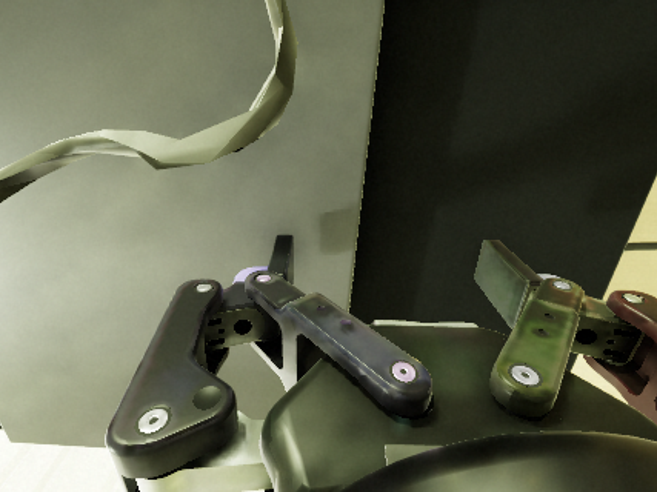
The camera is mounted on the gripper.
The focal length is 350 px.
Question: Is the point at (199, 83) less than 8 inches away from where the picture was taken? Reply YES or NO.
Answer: YES

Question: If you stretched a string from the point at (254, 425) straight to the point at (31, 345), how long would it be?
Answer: About 8 inches

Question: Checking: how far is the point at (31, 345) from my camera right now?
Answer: About 8 inches

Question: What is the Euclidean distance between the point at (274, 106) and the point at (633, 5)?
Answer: About 7 inches

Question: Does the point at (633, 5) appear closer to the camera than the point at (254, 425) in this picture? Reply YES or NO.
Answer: NO

